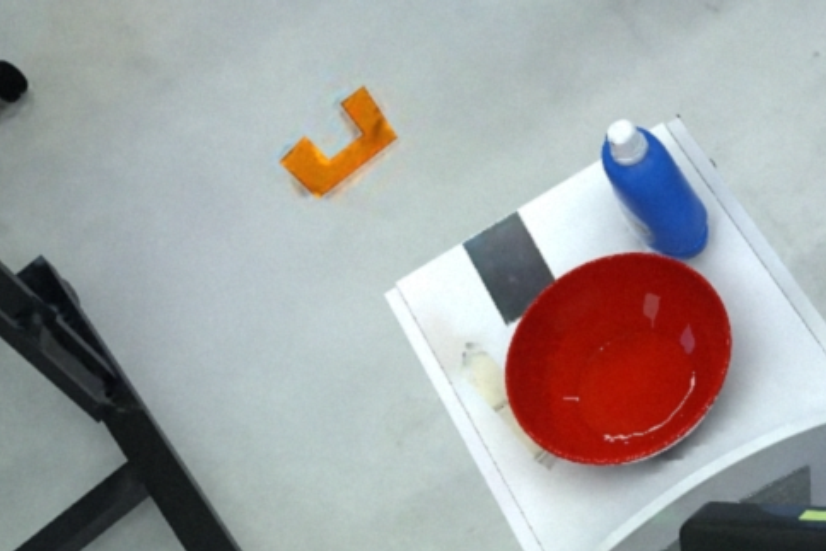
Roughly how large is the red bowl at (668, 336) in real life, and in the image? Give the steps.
Real size ≈ 15.4 cm
Edges: (507, 359), (730, 359)
Size in pixels = 730 − 507 = 223 px
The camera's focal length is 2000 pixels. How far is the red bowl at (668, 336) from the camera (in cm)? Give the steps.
Distance = focal length × real size ÷ size in pixels = 2000 × 15.4 ÷ 223 = 138.1 cm
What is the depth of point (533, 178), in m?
2.529
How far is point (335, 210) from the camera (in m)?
2.614
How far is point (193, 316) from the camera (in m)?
2.615
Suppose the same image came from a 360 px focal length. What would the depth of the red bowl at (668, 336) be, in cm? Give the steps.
Distance = focal length × real size ÷ size in pixels = 360 × 15.4 ÷ 223 = 24.9 cm
